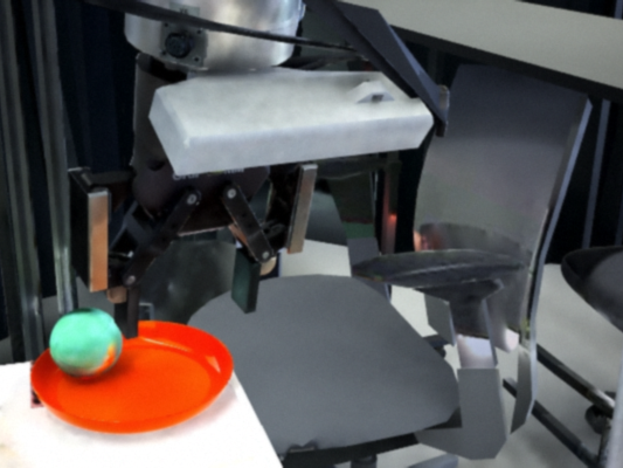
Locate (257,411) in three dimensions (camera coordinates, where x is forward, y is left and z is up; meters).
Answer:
(1.439, 0.087, -0.288)

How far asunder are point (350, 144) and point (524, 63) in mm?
975

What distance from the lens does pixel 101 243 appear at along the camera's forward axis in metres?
0.47

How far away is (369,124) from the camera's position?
0.42 metres

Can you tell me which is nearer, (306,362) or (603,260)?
(306,362)

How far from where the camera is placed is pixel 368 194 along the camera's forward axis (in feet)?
6.61

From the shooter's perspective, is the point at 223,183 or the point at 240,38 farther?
the point at 223,183

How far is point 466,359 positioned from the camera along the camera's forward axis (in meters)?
1.48

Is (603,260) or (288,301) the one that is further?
(603,260)

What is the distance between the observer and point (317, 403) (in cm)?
147.0

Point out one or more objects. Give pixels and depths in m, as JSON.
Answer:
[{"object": "green ball", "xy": [82, 357], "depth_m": 0.802}]

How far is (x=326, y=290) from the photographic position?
192.5 centimetres

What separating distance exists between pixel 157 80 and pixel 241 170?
0.267 ft

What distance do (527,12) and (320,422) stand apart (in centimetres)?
102.0

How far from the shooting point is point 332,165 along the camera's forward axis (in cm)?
194.2

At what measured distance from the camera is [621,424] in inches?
42.45

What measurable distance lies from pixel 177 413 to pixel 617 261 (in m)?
1.52

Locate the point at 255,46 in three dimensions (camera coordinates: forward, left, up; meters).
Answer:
(0.427, 0.027, 0.090)
